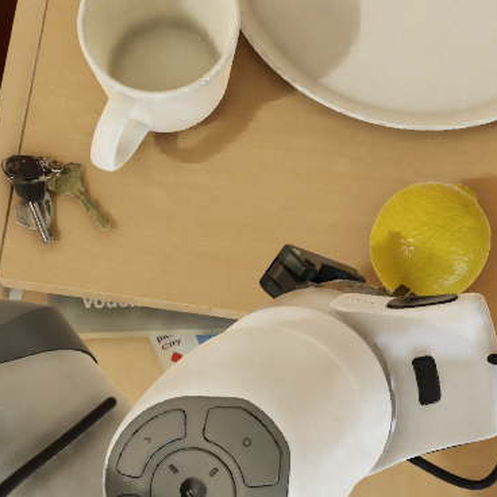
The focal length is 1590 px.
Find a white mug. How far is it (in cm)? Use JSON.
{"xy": [185, 79], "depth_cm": 99.6}
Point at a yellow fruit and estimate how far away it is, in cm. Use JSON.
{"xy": [435, 241], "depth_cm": 90.6}
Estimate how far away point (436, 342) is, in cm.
69.7
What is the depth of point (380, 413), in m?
0.679
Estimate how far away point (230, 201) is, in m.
0.984
